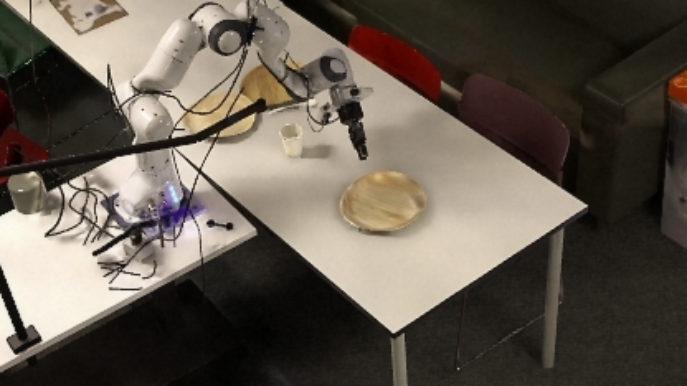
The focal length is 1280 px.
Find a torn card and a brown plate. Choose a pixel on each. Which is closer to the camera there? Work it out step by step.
Torn card: at (91, 10), depth ≈ 488.2 cm
Brown plate: at (392, 208), depth ≈ 390.5 cm
Compare the depths: 390.5 < 488.2
Closer: brown plate
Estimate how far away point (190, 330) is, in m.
4.42
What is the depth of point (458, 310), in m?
4.56
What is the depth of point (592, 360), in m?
4.32
